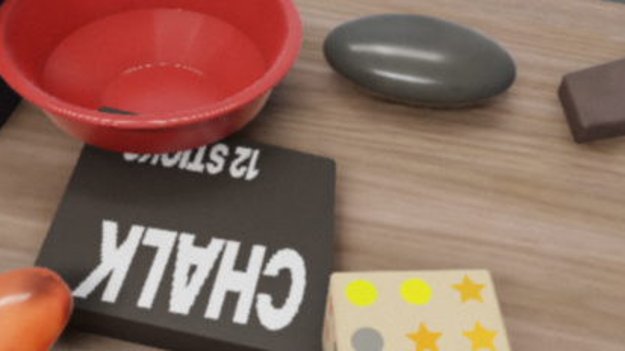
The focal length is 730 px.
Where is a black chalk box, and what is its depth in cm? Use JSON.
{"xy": [135, 250], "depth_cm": 33.0}
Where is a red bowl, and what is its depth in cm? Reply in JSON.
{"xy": [112, 32], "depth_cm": 43.0}
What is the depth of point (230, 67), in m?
0.43
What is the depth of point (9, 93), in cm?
39.9
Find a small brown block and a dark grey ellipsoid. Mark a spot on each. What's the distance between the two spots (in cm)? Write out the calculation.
Small brown block: pixel (590, 91), depth ≈ 44.2 cm
Dark grey ellipsoid: pixel (397, 44), depth ≈ 42.0 cm
Gap in the image plane ≈ 12.1 cm
Depth gap = 44.2 - 42.0 = 2.2 cm
Distance = sqrt(gap in the image plane^2 + depth gap^2) = sqrt(12.1^2 + 2.2^2) = 12.3 cm
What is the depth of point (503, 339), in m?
0.26
